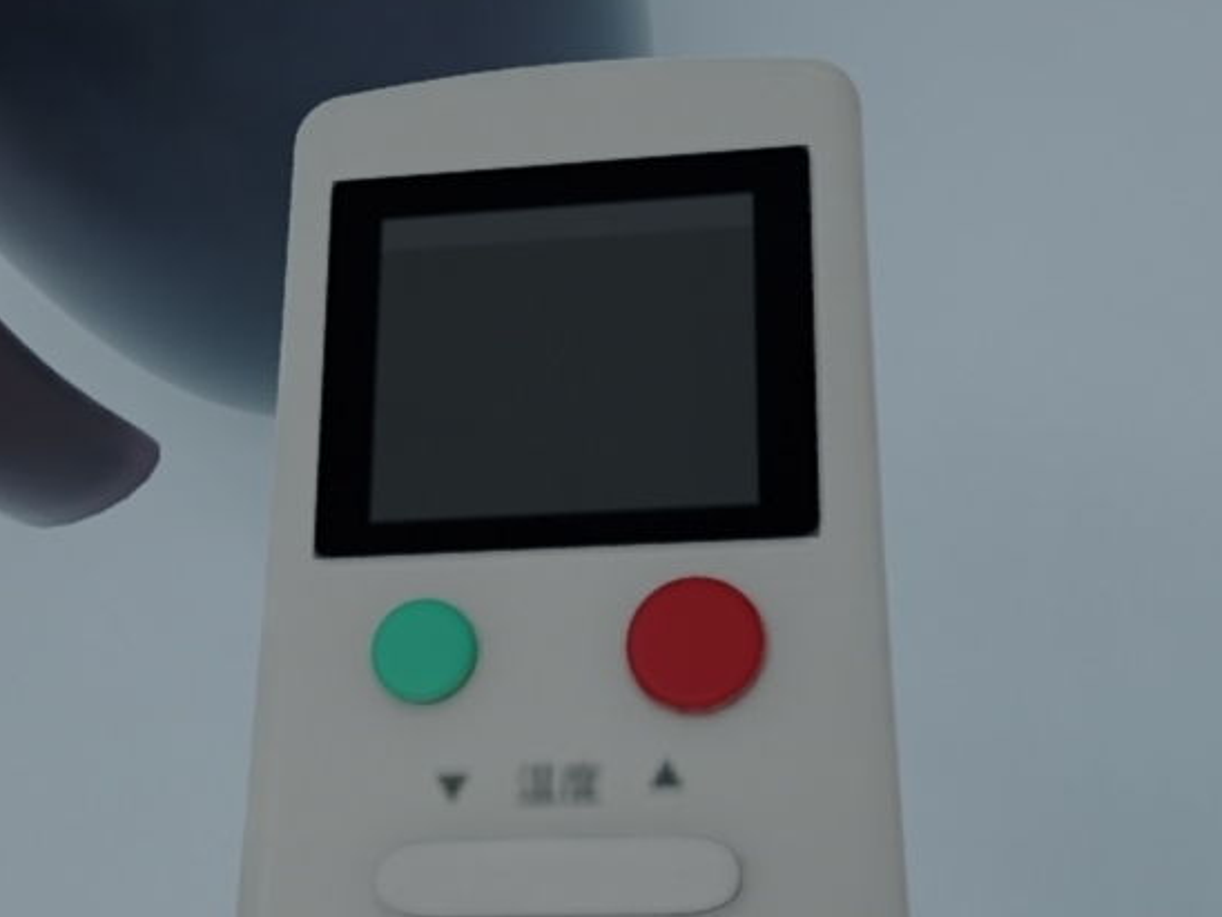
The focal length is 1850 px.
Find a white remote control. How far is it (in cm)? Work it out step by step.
Location: (498, 313)
Edge pixels: (259, 657), (891, 657)
Span in the image = 891 - 259 = 632 px
True span ≈ 3.8 cm
Distance from the camera = focal length · true span / span in the image = 1850 · 3.8 / 632 = 11.1 cm
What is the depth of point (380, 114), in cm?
12.2
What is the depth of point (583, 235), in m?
0.117
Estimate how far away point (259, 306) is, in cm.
31.9
